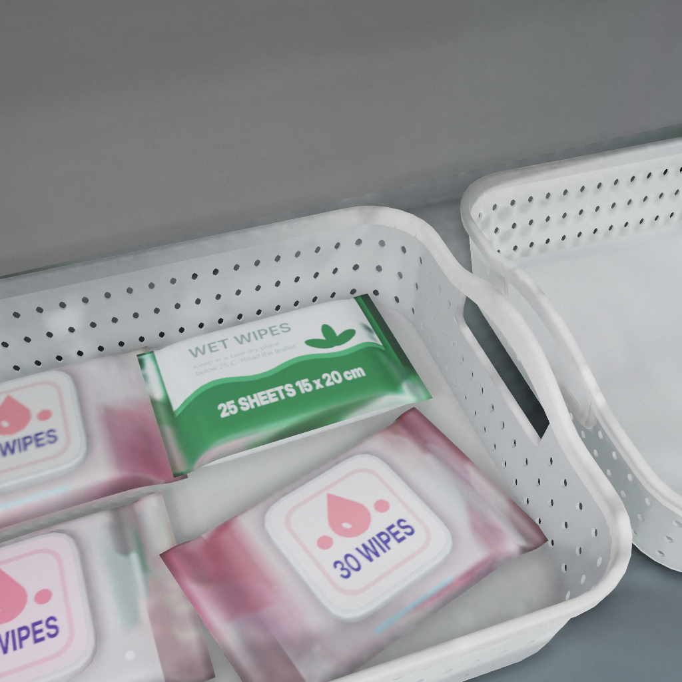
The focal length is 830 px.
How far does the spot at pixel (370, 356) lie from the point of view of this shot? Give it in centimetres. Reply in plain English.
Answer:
45.7 centimetres, roughly.
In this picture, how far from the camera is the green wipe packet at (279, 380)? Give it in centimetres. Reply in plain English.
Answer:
Around 44.3 centimetres.
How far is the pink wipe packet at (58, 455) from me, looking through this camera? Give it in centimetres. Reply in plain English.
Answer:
I'd say 40.3 centimetres.
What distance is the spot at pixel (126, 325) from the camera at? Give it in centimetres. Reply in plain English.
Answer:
That's 47.3 centimetres.
